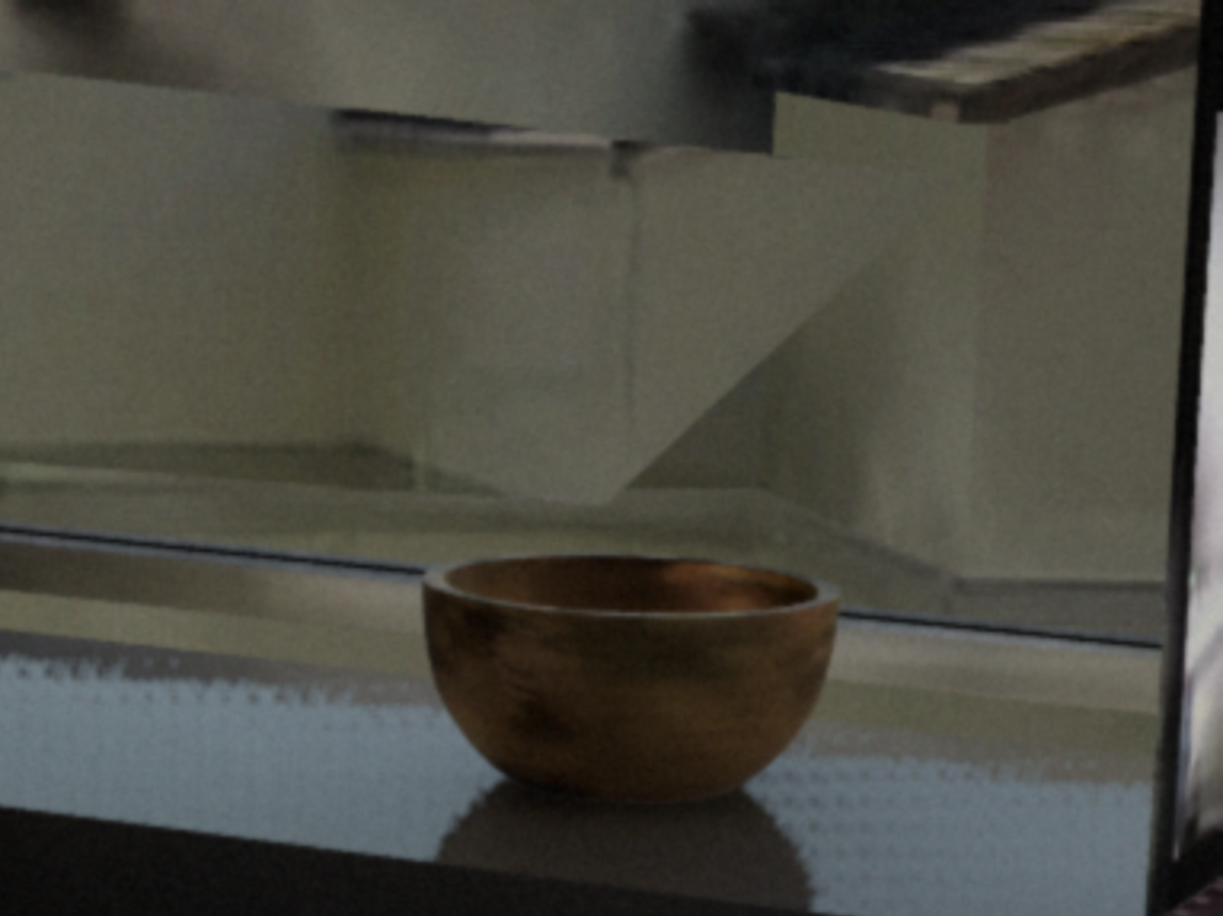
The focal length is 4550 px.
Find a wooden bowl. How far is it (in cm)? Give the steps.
Position in the image: (608, 646)
Opposite edges: (431, 667), (823, 688)
Size in the image = sqrt((823 - 431)^2 + (688 - 667)^2) = 393 px
Physical size: about 27.5 cm
Distance = focal length * physical size / size in the image = 4550 * 27.5 / 393 = 318.4 cm
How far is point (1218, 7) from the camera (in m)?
2.66
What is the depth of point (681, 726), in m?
3.12
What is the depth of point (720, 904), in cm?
288.2
